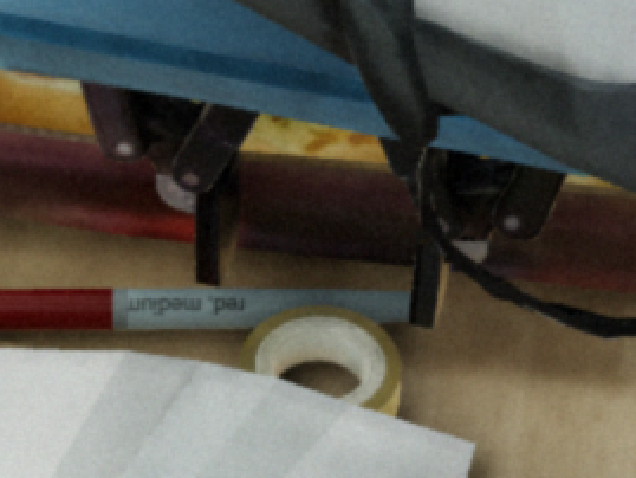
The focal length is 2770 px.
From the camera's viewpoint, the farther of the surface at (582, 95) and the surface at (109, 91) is the surface at (109, 91).
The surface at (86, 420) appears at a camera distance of 75.0 centimetres.
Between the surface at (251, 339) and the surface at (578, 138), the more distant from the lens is the surface at (251, 339).
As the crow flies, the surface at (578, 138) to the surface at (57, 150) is 43.2 centimetres.
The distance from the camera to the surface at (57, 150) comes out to 78.9 centimetres.
